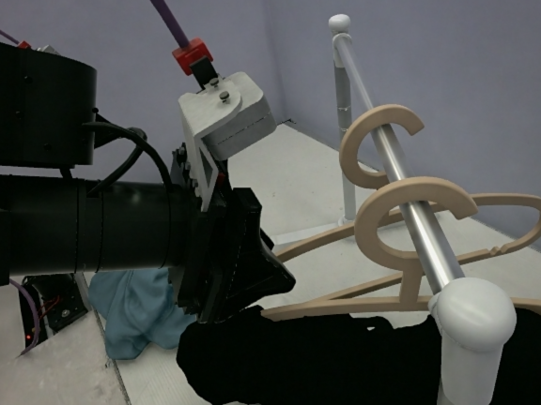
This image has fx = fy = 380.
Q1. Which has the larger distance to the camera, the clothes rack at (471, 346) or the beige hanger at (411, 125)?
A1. beige hanger

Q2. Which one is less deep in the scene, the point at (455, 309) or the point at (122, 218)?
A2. point at (455, 309)

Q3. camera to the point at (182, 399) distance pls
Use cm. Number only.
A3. 60.1

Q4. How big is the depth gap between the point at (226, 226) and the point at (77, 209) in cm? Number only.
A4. 3.6

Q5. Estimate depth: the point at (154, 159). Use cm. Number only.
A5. 22.8

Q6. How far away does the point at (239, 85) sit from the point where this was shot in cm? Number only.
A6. 22.0

